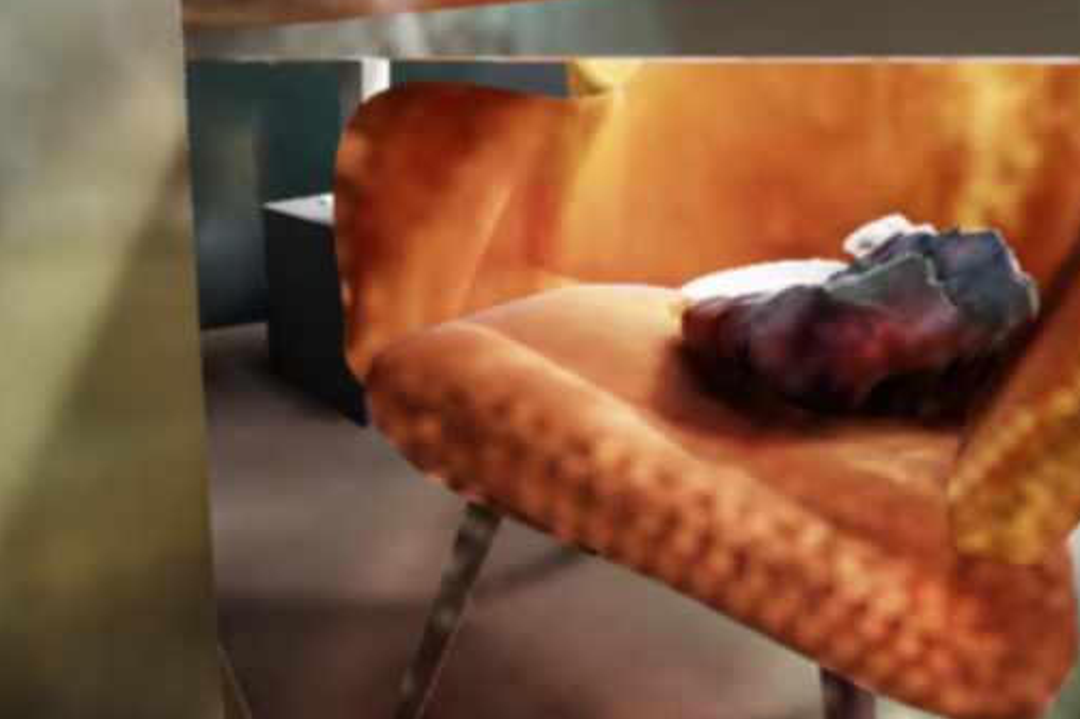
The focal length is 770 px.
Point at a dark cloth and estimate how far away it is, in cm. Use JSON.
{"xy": [904, 328], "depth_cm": 53.1}
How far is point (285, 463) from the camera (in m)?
1.307
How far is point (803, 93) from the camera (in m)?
0.926
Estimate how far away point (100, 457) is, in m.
0.371
